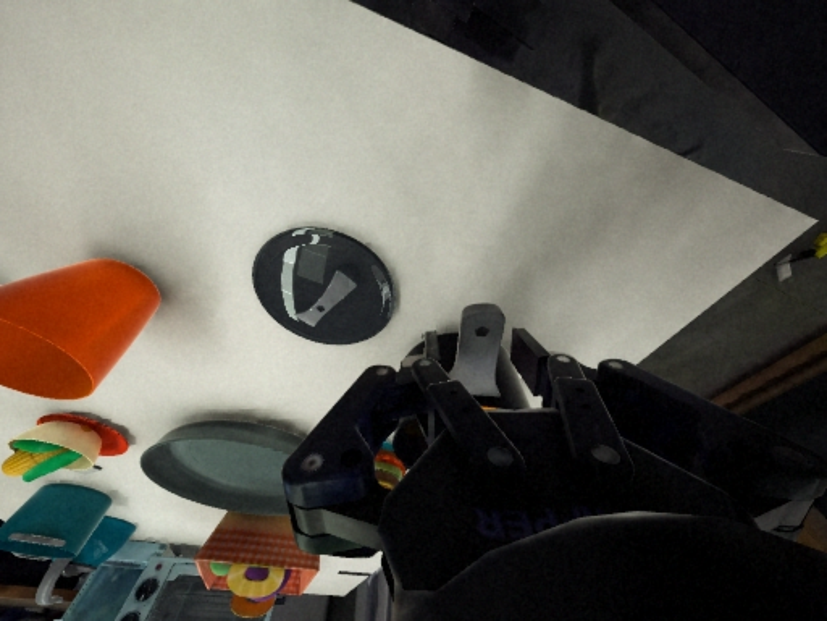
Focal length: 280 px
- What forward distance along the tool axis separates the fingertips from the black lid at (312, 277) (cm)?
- approx. 4.6 cm
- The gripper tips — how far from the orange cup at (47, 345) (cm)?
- approx. 29.7 cm
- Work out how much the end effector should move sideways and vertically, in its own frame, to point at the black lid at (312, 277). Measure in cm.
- 11.0 cm left; 3.0 cm up
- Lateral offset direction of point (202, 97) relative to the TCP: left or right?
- left
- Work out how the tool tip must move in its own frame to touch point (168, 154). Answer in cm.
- 18.2 cm left; 10.7 cm up; 3.1 cm forward
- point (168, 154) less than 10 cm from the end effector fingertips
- no
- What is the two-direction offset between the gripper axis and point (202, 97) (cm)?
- 14.8 cm left; 13.2 cm up
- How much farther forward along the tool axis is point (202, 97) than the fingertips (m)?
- approx. 0.022 m
